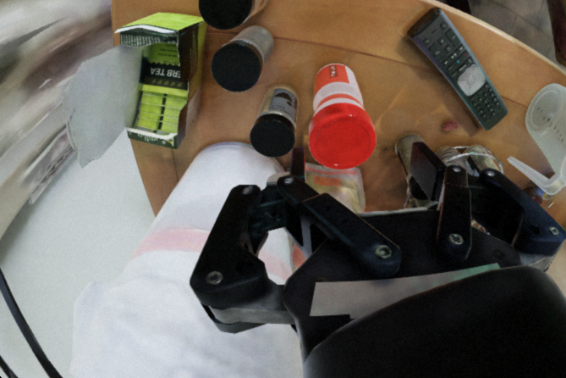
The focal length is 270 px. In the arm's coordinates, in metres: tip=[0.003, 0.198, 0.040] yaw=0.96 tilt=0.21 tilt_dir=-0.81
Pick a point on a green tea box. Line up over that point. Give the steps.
Green tea box: pixel (119, 92)
Going straight down, the gripper lands at: (352, 125)
Gap right in the image ≈ -0.228 m
Gap up in the image ≈ 0.029 m
Image right, in the arm's axes = (cos(yaw), sin(yaw)) = (cos(0.96), sin(0.96)) = (0.574, 0.819)
Image up, in the arm's axes = (-sin(yaw), cos(yaw)) = (-0.819, 0.574)
Move = gap right × image right + gap up × image up = -0.228 × (0.574, 0.819) + 0.029 × (-0.819, 0.574) = (-0.155, -0.170) m
New position = tip + move = (0.003, 0.198) + (-0.155, -0.170) = (-0.152, 0.028) m
Length of the move = √((-0.155)² + (-0.170)²) = 0.230 m
Lined up before the move (within 0.02 m)? 0.230 ≥ 0.02, so no
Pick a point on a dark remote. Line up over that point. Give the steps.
Dark remote: pixel (458, 67)
Going straight down, the gripper lands at: (352, 125)
Gap right in the image ≈ 0.140 m
Gap up in the image ≈ 0.018 m
Image right, in the arm's axes = (cos(yaw), sin(yaw)) = (cos(0.96), sin(0.96)) = (0.574, 0.819)
Image up, in the arm's axes = (-sin(yaw), cos(yaw)) = (-0.819, 0.574)
Move = gap right × image right + gap up × image up = 0.140 × (0.574, 0.819) + 0.018 × (-0.819, 0.574) = (0.066, 0.125) m
New position = tip + move = (0.003, 0.198) + (0.066, 0.125) = (0.069, 0.323) m
Length of the move = √(0.066² + 0.125²) = 0.141 m
Lined up before the move (within 0.02 m)? 0.141 ≥ 0.02, so no
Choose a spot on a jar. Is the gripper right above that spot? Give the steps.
Jar: pixel (283, 95)
Going straight down, the gripper lands at: (352, 125)
Gap right in the image ≈ -0.064 m
Gap up in the image ≈ -0.018 m, ignoring height (the point only appears above the landing spot because of the viewpoint)
Image right, in the arm's axes = (cos(yaw), sin(yaw)) = (cos(0.96), sin(0.96)) = (0.574, 0.819)
Image up, in the arm's axes = (-sin(yaw), cos(yaw)) = (-0.819, 0.574)
Move = gap right × image right + gap up × image up = -0.064 × (0.574, 0.819) + (-0.018) × (-0.819, 0.574) = (-0.022, -0.063) m
New position = tip + move = (0.003, 0.198) + (-0.022, -0.063) = (-0.019, 0.135) m
Length of the move = √((-0.022)² + (-0.063)²) = 0.067 m
Lined up (within 0.02 m)? 0.067 ≥ 0.02, so no
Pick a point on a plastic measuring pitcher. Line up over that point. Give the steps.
Plastic measuring pitcher: pixel (561, 117)
Going straight down, the gripper lands at: (352, 125)
Gap right in the image ≈ 0.302 m
Gap up in the image ≈ -0.012 m, ignoring height (the point only appears above the landing spot because of the viewpoint)
Image right, in the arm's axes = (cos(yaw), sin(yaw)) = (cos(0.96), sin(0.96)) = (0.574, 0.819)
Image up, in the arm's axes = (-sin(yaw), cos(yaw)) = (-0.819, 0.574)
Move = gap right × image right + gap up × image up = 0.302 × (0.574, 0.819) + (-0.012) × (-0.819, 0.574) = (0.183, 0.240) m
New position = tip + move = (0.003, 0.198) + (0.183, 0.240) = (0.186, 0.438) m
Length of the move = √(0.183² + 0.240²) = 0.302 m
Lined up before the move (within 0.02 m)? 0.302 ≥ 0.02, so no
